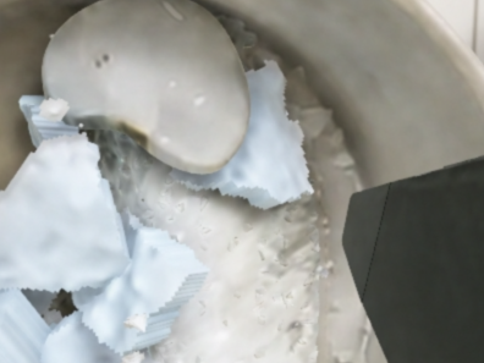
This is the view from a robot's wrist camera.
From the jaws, how far left or right is the spot at pixel [88, 109]? Reply in plain English.
With respect to the gripper tips, the lateral displacement of the spot at pixel [88, 109] is 2.1 cm to the left.
I need to line up with the spot at pixel [174, 67]. How far sideways? Reply in plain English.
The lateral offset of the spot at pixel [174, 67] from the gripper fingertips is 0.3 cm to the right.
Advance the TCP 10 cm along its approach direction: would it remain short of the spot at pixel [88, 109]?
No
